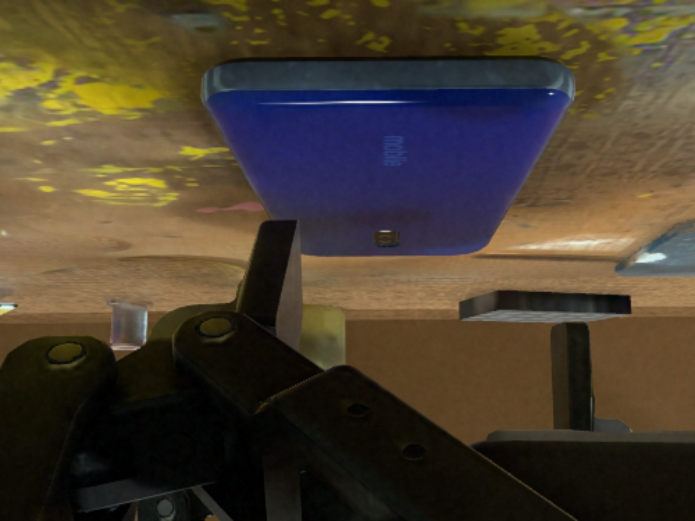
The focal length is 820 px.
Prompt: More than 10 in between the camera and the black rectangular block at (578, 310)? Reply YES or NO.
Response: YES.

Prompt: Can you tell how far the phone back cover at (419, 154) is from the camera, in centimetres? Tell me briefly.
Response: The phone back cover at (419, 154) has a depth from the camera of 20.0 cm.

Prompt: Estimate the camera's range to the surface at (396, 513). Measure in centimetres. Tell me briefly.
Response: Seen from the camera, the surface at (396, 513) lies at a depth of 7.6 cm.

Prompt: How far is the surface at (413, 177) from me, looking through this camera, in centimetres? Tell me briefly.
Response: Relative to the camera, the surface at (413, 177) sits at a depth of 21.9 cm.

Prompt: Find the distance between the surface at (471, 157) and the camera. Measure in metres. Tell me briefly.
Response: Measured from the camera, the surface at (471, 157) is 0.202 m away.

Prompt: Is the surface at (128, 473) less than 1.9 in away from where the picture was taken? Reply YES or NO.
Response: NO.

